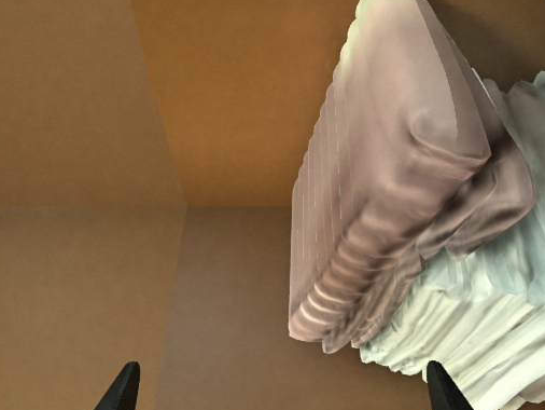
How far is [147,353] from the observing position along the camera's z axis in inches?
20.26

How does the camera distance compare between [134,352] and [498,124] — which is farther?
[134,352]

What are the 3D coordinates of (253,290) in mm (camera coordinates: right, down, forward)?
(-27, 121, 569)

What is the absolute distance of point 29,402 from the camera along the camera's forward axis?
46.3cm

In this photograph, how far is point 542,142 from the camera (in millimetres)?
329

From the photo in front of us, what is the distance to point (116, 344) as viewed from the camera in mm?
522

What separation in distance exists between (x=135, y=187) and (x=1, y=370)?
36.5 cm

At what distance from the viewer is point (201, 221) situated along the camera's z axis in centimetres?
64.8

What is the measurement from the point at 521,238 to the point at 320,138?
24.0cm

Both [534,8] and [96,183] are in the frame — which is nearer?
[534,8]

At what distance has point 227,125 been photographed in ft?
1.732

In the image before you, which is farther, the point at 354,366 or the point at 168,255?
the point at 168,255

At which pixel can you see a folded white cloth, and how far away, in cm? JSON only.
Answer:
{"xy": [413, 302], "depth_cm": 32.4}

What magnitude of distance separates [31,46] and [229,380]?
493 millimetres

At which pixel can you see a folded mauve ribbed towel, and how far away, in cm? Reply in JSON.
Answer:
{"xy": [373, 174], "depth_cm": 26.0}

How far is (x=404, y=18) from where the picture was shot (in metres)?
0.254

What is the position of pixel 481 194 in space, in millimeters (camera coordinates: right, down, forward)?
(133, -8, 236)

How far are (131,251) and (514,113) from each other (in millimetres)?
566

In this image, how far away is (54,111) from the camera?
1.662 feet
